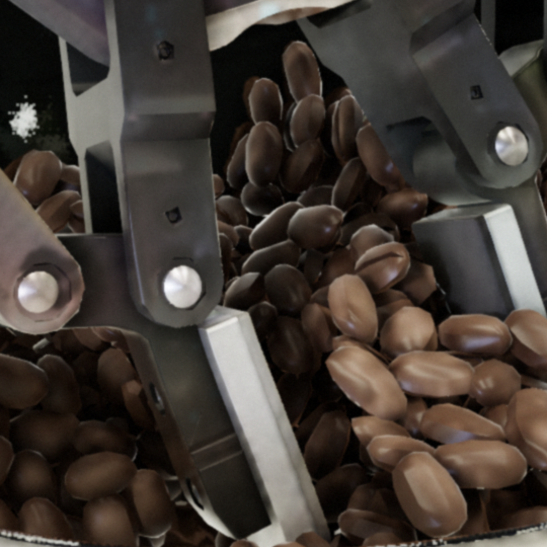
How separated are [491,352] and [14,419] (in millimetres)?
70

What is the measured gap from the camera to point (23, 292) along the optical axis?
0.191 meters

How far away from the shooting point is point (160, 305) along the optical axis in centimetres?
19.9

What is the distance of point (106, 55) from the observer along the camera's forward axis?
0.209 meters

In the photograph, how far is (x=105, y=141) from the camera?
0.666 ft

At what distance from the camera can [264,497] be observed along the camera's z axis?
20.8 centimetres

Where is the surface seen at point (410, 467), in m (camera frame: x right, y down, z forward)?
(0.017, 0.024, 0.187)

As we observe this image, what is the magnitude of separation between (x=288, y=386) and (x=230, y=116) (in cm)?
7.0

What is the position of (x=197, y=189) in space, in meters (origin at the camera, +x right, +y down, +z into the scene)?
(-0.010, -0.011, 0.200)

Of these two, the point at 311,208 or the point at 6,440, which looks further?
the point at 311,208

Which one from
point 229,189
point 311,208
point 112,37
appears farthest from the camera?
point 229,189

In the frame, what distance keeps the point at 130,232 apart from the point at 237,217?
0.076 m

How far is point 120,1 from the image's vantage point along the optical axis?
0.191 m

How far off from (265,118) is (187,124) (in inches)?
3.22

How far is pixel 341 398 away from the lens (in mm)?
231

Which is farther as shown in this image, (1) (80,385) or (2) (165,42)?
(1) (80,385)

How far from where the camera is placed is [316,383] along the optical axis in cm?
23.0

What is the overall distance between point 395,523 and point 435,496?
0.017m

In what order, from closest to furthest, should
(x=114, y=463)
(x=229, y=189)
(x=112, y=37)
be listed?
1. (x=112, y=37)
2. (x=114, y=463)
3. (x=229, y=189)

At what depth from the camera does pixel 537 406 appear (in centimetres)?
20.0

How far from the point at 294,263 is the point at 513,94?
0.044 meters

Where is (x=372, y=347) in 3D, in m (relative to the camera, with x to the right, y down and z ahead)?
(0.014, 0.011, 0.219)

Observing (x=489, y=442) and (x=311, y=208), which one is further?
(x=311, y=208)
